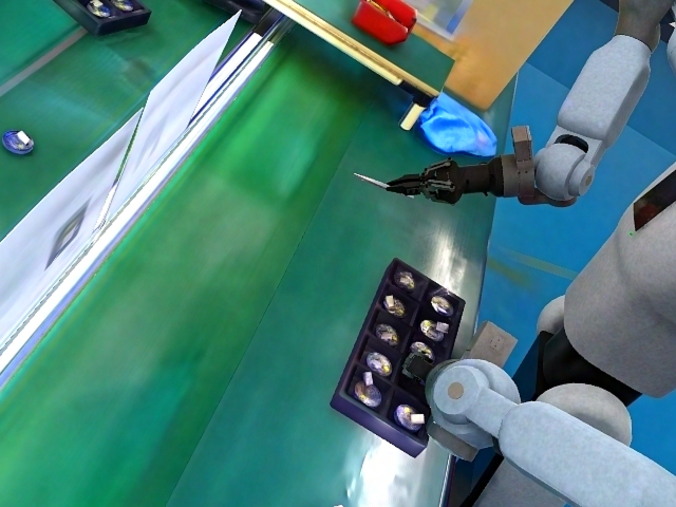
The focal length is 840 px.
(1) Depth estimate for the point at column 635, row 23, please. (Unit: centimetres) Just the number.
Solution: 142
(2) Please give distance of the black tray near column 110, row 25 from the blue crumpled cloth near column 466, row 138. (Unit: centimetres) Just the number.
Solution: 77
(3) How far does the black tray near column 110, row 25 lie from the point of view of this shot in centimetres? Just the number.
Solution: 149
(4) Camera distance of the blue crumpled cloth near column 466, row 138 in centimetres? Just the number.
Solution: 180
(5) Say the depth of the point at column 659, row 240. (Unit: centimetres) Just the number.
Solution: 107
(6) Compute the depth of the red plastic bin near column 364, row 13 in camera coordinates. (Unit: centimetres) Just the number.
Solution: 170
